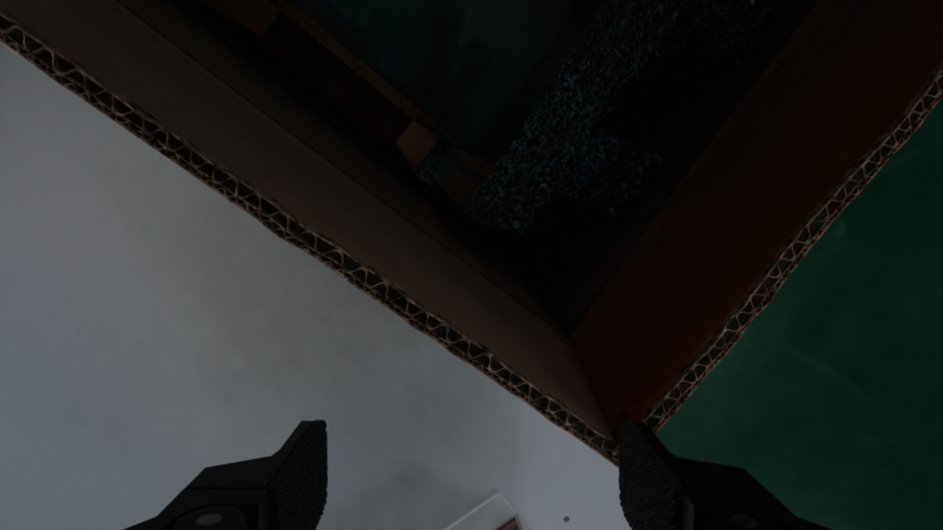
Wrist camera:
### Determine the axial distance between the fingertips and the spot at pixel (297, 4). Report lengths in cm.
Along the gripper's pointing direction, the spot at pixel (297, 4) lies ahead of the fingertips by 21.9 cm.

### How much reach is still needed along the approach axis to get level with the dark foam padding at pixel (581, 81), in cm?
The dark foam padding at pixel (581, 81) lies ahead of the gripper tips, along the gripper axis, by 18.2 cm.

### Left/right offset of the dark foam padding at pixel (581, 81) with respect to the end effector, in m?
Lining my fingers up with the dark foam padding at pixel (581, 81) takes a sideways move of 0.055 m to the right.

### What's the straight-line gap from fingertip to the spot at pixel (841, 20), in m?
From the fingertips, the distance to the spot at pixel (841, 20) comes to 0.244 m.

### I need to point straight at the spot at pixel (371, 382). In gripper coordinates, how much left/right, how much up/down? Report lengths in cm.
The alignment correction needed for the spot at pixel (371, 382) in gripper coordinates is 6.2 cm to the left and 5.0 cm down.

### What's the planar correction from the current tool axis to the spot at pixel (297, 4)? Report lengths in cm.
The sideways and vertical offset from the gripper's axis to the spot at pixel (297, 4) is 9.7 cm to the left and 16.9 cm up.

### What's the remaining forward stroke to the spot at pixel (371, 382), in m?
Along the gripper's pointing direction, the spot at pixel (371, 382) lies ahead of the fingertips by 0.238 m.

